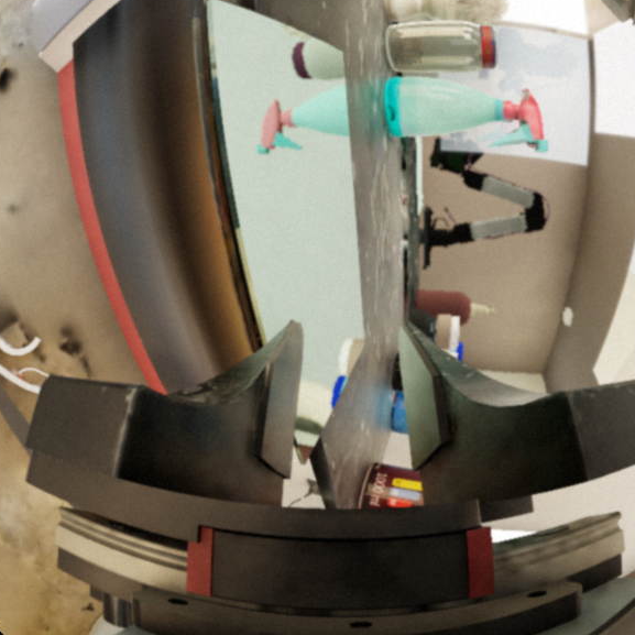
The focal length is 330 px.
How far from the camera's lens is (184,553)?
3.0 centimetres

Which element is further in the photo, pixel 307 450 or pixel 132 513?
pixel 307 450

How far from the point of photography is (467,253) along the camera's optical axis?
513 millimetres

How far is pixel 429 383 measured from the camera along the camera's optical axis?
0.089 m

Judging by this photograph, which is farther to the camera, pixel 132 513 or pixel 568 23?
pixel 568 23

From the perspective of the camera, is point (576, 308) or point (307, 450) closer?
point (307, 450)

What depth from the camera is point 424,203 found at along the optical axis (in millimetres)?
497

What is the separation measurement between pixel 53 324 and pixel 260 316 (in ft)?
3.543

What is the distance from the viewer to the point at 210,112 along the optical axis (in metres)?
0.149

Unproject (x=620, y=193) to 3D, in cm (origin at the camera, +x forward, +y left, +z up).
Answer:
(34.0, -48.1, 20.1)

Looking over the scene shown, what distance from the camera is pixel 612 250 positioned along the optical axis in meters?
0.392

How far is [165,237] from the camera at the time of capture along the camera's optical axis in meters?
0.201

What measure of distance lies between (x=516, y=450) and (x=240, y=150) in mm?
148

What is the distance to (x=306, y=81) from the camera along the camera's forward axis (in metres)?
0.170

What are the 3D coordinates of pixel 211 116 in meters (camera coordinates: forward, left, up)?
(0.151, 0.060, 0.108)

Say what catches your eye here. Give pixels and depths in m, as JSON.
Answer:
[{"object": "white brush", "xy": [467, 0], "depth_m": 0.244}, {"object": "teal trigger spray bottle", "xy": [442, 105], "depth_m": 0.315}]

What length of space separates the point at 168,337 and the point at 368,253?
219 mm

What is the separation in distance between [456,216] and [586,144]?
10.12 inches
